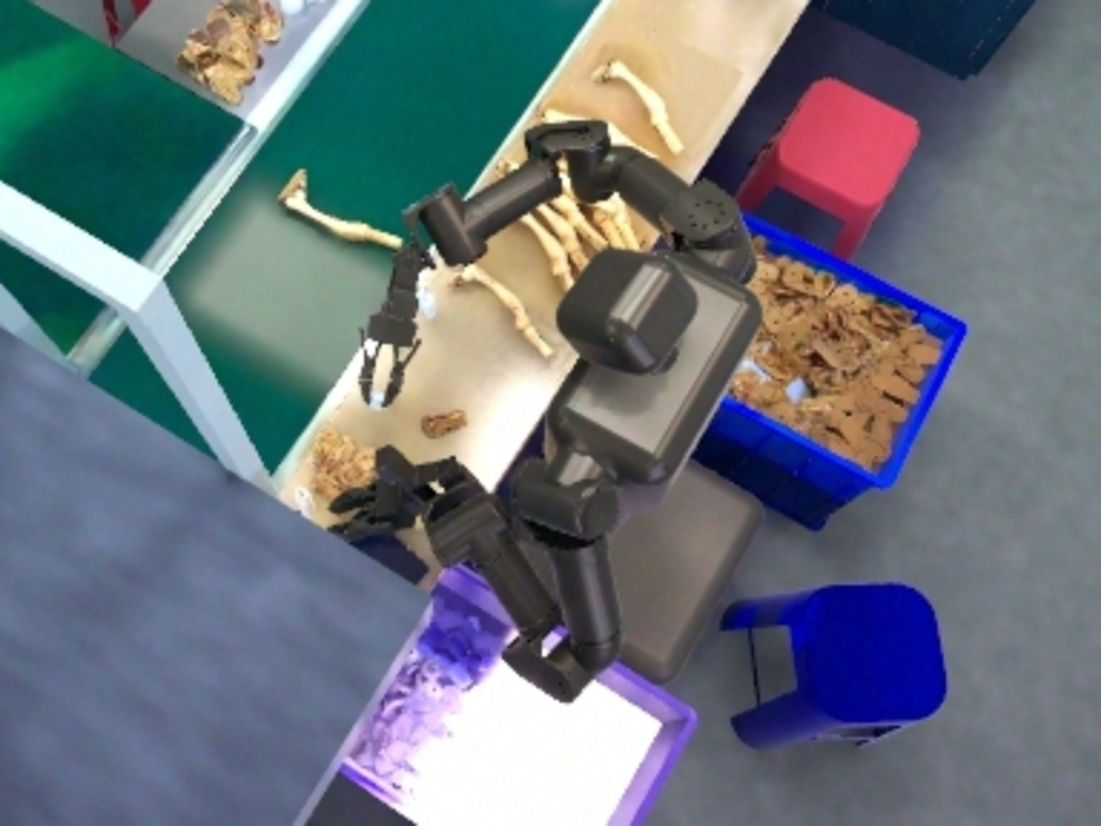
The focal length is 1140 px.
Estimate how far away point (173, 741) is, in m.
1.598
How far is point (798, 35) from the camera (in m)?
3.129
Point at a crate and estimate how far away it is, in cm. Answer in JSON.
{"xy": [660, 747], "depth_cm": 203.9}
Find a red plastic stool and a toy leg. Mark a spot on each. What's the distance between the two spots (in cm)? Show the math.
Red plastic stool: at (858, 170), depth ≈ 249.2 cm
Toy leg: at (339, 230), depth ≈ 211.1 cm
Offset across the image ≈ 112.1 cm
Depth offset = 249.2 - 211.1 = 38.1 cm
Distance = √(offset across the image² + depth offset²) = √(112.1² + 38.1²) = 118.4 cm
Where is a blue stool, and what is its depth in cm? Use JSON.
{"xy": [870, 641], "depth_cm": 218.6}
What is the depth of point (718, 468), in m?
2.735
